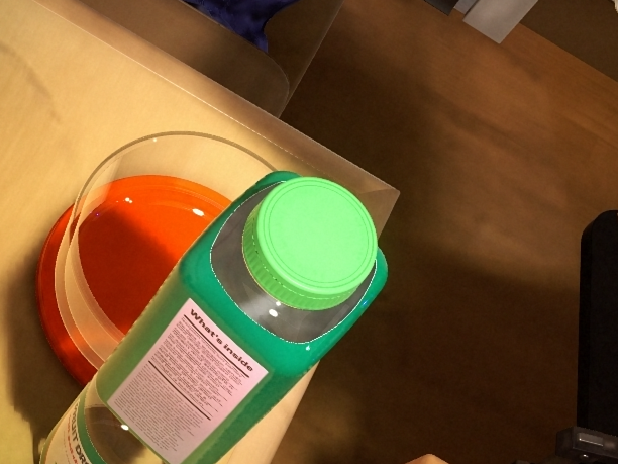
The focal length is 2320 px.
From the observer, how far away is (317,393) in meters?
2.294

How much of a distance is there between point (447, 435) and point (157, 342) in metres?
1.255

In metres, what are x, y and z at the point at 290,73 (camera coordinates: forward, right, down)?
(1.920, -0.015, -0.131)

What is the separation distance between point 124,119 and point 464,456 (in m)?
0.972

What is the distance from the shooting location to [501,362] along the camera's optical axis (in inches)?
93.82

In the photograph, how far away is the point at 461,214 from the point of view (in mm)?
2439

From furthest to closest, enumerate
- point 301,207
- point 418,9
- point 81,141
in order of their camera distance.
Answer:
point 418,9
point 81,141
point 301,207

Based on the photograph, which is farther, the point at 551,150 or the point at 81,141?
the point at 551,150

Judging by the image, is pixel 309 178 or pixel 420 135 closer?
pixel 309 178

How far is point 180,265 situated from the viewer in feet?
3.458

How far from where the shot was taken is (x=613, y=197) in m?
2.516

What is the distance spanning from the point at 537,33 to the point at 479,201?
0.232 m

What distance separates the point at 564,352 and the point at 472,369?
112 mm

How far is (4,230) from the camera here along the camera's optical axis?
1.378m

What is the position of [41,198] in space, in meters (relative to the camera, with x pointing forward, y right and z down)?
(1.395, -0.160, -0.020)

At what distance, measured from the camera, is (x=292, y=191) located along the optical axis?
3.411 feet

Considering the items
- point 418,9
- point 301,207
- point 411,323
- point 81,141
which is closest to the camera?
point 301,207

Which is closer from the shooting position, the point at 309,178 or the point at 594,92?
the point at 309,178

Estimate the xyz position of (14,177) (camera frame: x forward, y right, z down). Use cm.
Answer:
(139.5, -17.7, -3.3)

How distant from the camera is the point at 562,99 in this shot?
254.6 cm

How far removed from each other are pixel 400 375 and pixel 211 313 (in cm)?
129.8

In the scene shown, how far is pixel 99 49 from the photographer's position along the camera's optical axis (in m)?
1.451

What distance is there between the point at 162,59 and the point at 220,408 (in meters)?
0.415
